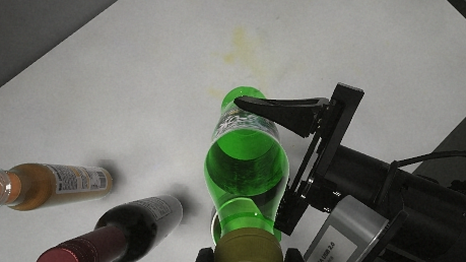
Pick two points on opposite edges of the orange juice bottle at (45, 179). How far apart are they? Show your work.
Physical size ≈ 5.1 cm
Opposite edges: (45, 163), (46, 208)
Size in the image = √((46 − 45)² + (208 − 163)²) = 45 px
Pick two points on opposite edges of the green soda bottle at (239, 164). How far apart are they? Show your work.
Physical size ≈ 5.8 cm
Opposite edges: (204, 166), (289, 163)
Size in the image = √((289 − 204)² + (166 − 163)²) = 85 px
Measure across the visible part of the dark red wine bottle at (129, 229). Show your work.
Physical size ≈ 5.7 cm
Opposite edges: (118, 205), (142, 257)
Size in the image = √((142 − 118)² + (257 − 205)²) = 57 px
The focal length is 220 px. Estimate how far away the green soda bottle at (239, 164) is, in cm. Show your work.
Distance from the camera = focal length × physical size / size in the image = 220 × 5.8 / 85 = 15.0 cm
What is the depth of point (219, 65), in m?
0.405
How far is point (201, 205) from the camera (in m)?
0.377
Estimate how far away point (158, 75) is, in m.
0.397
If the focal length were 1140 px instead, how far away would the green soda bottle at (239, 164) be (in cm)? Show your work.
Distance from the camera = focal length × physical size / size in the image = 1140 × 5.8 / 85 = 77.8 cm
